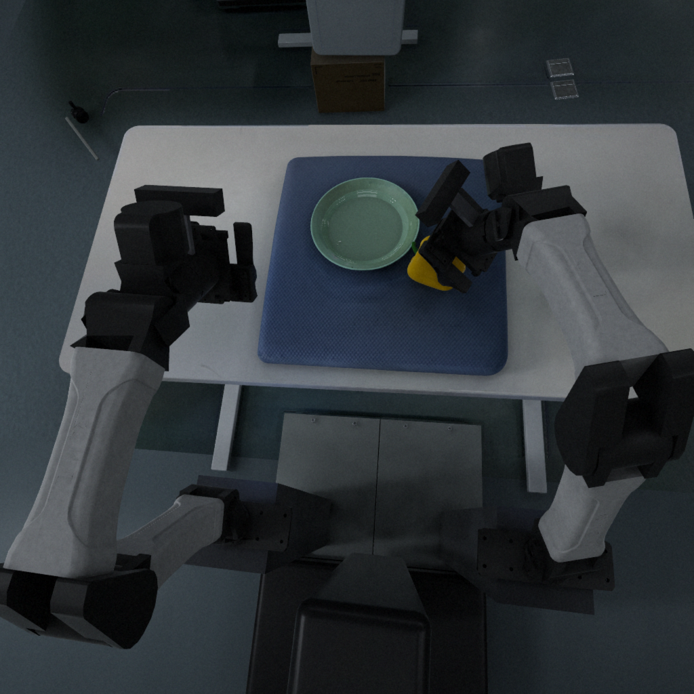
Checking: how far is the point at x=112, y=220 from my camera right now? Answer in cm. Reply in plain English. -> From the viewpoint of this photo, the point at x=112, y=220 is 100.6 centimetres away.
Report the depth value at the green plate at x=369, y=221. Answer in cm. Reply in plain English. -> As far as I can tell, the green plate at x=369, y=221 is 89.0 centimetres from the camera.
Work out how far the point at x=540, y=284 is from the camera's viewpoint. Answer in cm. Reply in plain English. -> The camera sees the point at x=540, y=284 at a depth of 50.4 centimetres.
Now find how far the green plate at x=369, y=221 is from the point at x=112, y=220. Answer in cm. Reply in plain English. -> Going straight from the point at x=112, y=220 to the green plate at x=369, y=221 covers 55.6 centimetres.
